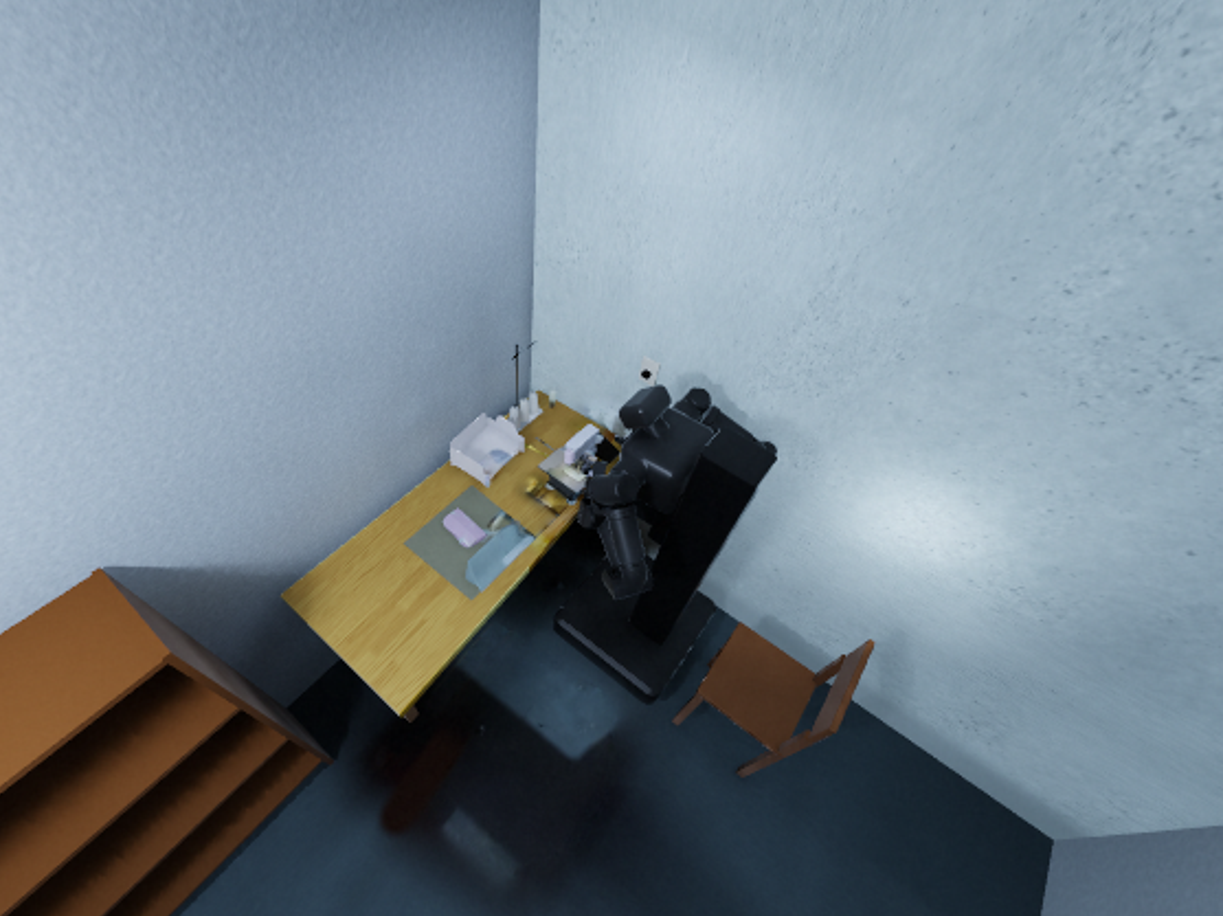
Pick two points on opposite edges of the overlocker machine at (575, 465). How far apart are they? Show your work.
Real span: about 28.6 cm
Edges: (552, 489), (603, 438)
Span in pixels = sqrt((603 - 552)^2 + (489 - 438)^2) = 72 px
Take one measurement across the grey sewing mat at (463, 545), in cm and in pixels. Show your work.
Real span: about 33.6 cm
Edges: (437, 573), (500, 509)
Span in pixels = sqrt((500 - 437)^2 + (573 - 509)^2) = 90 px
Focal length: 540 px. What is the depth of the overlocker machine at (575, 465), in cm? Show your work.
Distance from the camera = focal length * real span / span in pixels = 540 * 28.6 / 72 = 214.5 cm
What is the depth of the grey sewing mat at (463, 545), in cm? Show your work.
Distance from the camera = focal length * real span / span in pixels = 540 * 33.6 / 90 = 201.6 cm
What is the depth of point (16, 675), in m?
1.129
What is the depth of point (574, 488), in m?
2.012
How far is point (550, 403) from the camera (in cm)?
238.8
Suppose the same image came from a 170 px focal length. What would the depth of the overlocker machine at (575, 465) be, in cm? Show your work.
Distance from the camera = focal length * real span / span in pixels = 170 * 28.6 / 72 = 67.5 cm
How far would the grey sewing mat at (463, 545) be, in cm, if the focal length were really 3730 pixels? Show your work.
Distance from the camera = focal length * real span / span in pixels = 3730 * 33.6 / 90 = 1392.5 cm
